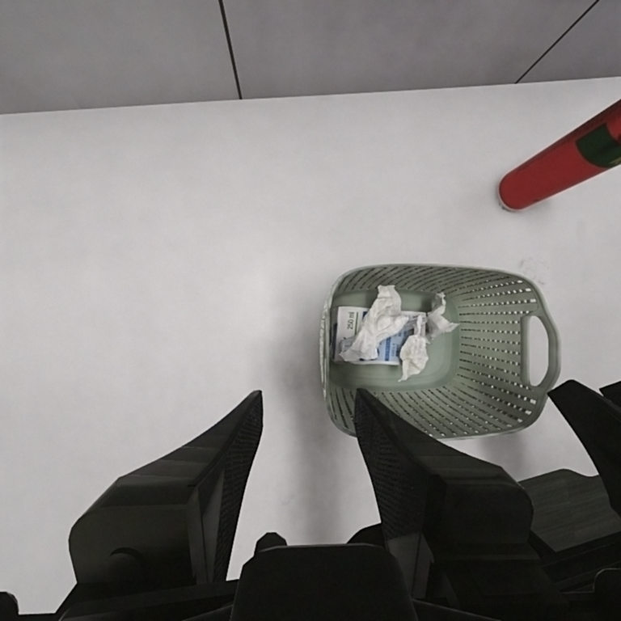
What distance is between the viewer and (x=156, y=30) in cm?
18.6

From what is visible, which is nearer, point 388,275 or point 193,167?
point 388,275

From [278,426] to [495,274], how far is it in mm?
291

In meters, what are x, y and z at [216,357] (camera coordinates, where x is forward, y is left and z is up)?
(0.248, 0.116, -0.058)

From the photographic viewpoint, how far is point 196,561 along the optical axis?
0.045 m

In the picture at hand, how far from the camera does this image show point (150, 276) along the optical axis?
9.51 inches

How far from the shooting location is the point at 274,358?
10.04 inches

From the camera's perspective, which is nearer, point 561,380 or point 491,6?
point 491,6

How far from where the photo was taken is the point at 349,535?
261 mm

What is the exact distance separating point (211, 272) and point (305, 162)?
188 millimetres

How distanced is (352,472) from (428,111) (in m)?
0.506

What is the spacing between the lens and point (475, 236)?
11.33 inches

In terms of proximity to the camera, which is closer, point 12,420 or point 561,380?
point 12,420

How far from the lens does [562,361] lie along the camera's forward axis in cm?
29.9

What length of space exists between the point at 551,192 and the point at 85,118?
1.863 feet

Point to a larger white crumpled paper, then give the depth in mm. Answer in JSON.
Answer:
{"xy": [386, 319], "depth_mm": 208}

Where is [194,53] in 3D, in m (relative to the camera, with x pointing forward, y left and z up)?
(0.207, 0.119, 0.264)

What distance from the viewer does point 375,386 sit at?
265 millimetres

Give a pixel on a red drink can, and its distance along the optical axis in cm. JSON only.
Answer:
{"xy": [593, 159], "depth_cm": 20.3}
